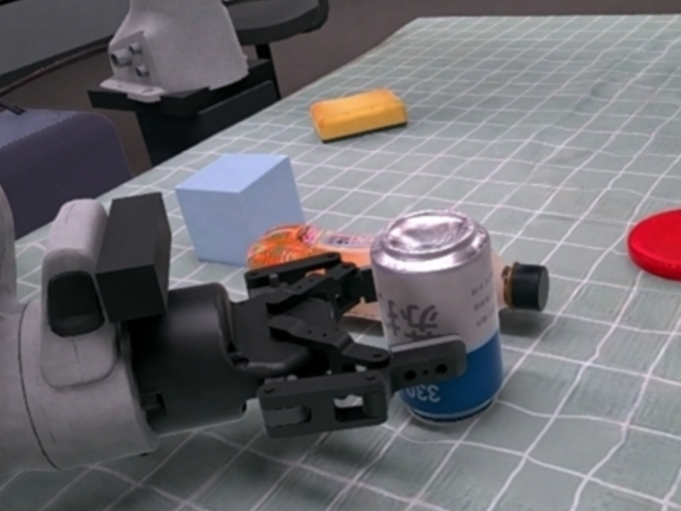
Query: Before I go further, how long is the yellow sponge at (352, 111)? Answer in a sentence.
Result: The longest visible dimension of the yellow sponge at (352, 111) is 0.102 meters.
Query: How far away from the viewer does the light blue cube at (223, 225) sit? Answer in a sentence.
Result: The depth of the light blue cube at (223, 225) is 0.667 meters.
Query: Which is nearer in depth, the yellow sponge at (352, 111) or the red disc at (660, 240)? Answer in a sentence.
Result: Looking at the yellow sponge at (352, 111) and the red disc at (660, 240), what sits nearer the lens is the red disc.
